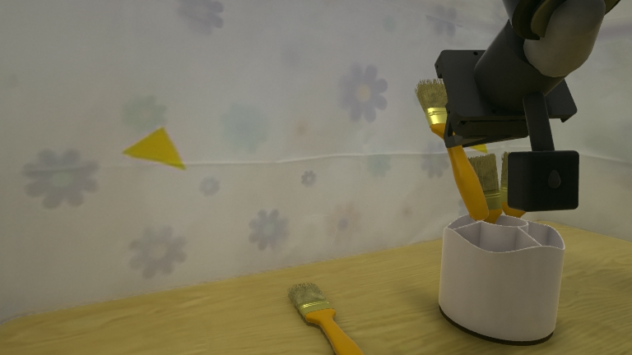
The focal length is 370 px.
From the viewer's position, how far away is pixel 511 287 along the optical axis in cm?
37.2

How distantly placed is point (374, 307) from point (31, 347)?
362 millimetres

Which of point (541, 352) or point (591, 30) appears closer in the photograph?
point (591, 30)

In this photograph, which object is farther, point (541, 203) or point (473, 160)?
point (473, 160)

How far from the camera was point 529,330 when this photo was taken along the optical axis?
378 millimetres

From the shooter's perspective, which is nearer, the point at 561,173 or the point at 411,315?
the point at 561,173

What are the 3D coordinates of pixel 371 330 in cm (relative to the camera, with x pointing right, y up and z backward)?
(6.0, -16.6, -40.6)

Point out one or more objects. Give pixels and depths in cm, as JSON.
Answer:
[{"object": "white divided storage container", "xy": [514, 309], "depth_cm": 37.5}]

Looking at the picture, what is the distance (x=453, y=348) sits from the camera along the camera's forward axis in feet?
1.238

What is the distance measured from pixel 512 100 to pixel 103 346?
0.433 m

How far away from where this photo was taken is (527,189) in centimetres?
25.6

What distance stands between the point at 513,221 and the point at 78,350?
481 mm

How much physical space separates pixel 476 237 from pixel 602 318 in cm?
18.4

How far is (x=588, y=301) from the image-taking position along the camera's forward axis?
1.562 feet

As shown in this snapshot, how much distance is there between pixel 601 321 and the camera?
0.430 meters

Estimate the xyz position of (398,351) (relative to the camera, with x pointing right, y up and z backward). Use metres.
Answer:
(0.082, -0.172, -0.371)

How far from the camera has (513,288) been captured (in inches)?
14.64

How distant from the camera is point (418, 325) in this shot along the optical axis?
41.8 cm
